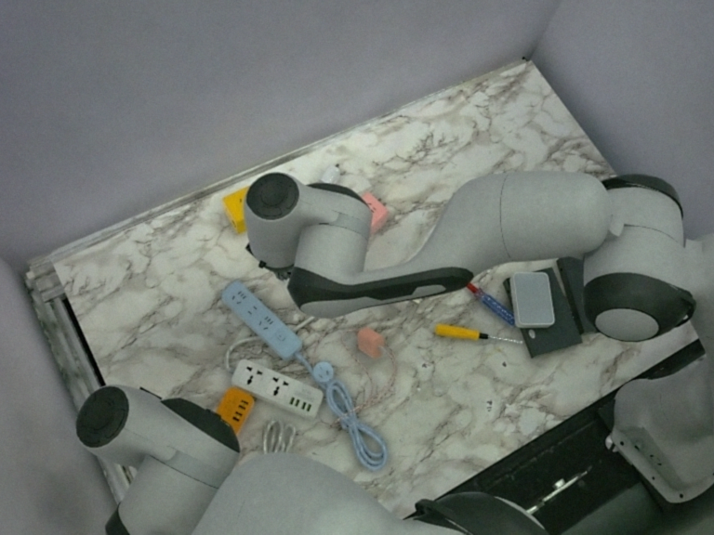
Compared with point 11,115, is the yellow screwdriver at pixel 456,332 closer to the camera? Yes or no? no
Compared with the grey flat box at pixel 528,307, is point 680,374 closer to the camera? Yes or no? yes
Compared with point 700,28, is point 416,155 closer to the camera? Yes or no? no
If I'm looking through this camera, how far away is the light blue power strip at pixel 244,298? Round it. Reply in plain English. Close to 123 cm.
Tell me which of point 294,2 and point 343,460 sits nearer to the lens. Reply in plain English. That would be point 294,2.
distance camera point 363,355
Round it. Reply in plain English. 124 cm, roughly.
what's the real distance the light blue power strip at pixel 244,298 to the grey flat box at pixel 528,307
Round it. Reply in plain English. Just about 53 cm.
